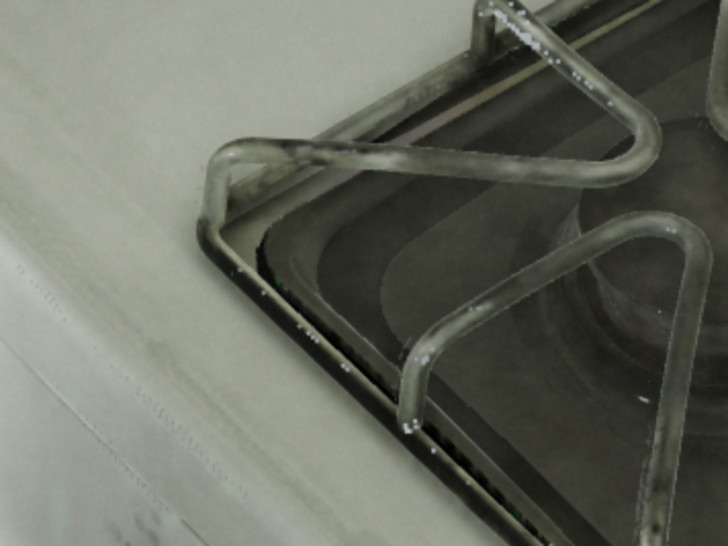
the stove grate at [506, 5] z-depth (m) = 1.53
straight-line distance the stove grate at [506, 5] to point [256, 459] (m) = 0.17
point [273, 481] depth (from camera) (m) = 1.44
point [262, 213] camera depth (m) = 1.53
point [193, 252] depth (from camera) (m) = 1.52
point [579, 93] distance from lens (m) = 1.57
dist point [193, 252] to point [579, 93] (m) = 0.14
